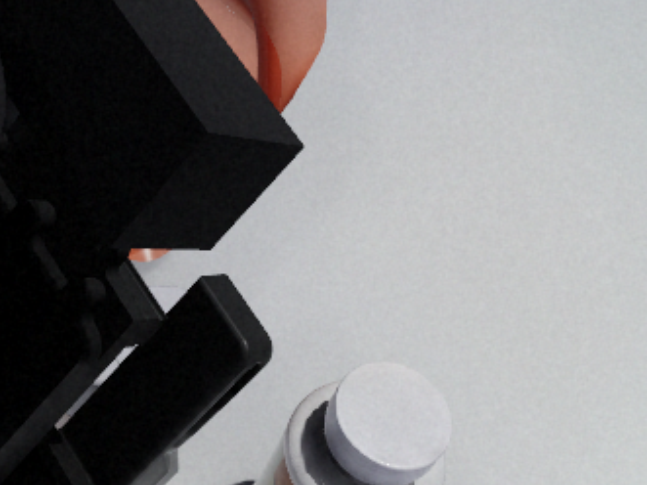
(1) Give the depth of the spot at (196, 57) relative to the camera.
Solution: 7.7 inches from the camera.
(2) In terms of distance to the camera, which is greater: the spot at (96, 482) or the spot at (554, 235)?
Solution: I think the spot at (554, 235).
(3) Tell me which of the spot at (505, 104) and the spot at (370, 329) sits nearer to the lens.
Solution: Going with the spot at (370, 329).
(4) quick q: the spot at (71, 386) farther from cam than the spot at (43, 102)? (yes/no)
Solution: Yes.
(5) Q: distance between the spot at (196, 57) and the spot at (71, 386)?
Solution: Just about 3.1 inches.
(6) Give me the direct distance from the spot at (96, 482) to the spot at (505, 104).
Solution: Best guess: 16.6 inches.
